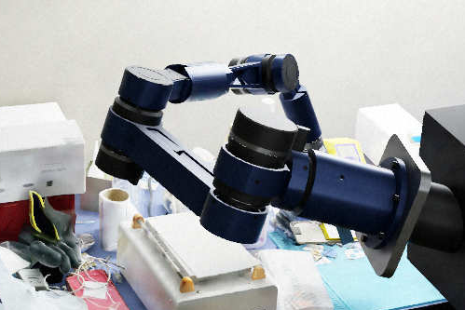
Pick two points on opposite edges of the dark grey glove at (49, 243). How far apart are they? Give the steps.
True size: about 14.2 cm
Opposite edges: (43, 202), (55, 282)
Apparent size = sqrt((55 - 43)^2 + (282 - 202)^2) = 81 px
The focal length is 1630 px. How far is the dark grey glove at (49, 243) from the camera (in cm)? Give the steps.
Depth = focal length * true size / apparent size = 1630 * 14.2 / 81 = 285.8 cm
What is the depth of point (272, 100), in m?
3.177
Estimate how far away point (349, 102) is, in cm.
338.7
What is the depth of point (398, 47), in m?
3.370
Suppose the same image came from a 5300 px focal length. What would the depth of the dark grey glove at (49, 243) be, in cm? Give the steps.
Depth = focal length * true size / apparent size = 5300 * 14.2 / 81 = 929.1 cm
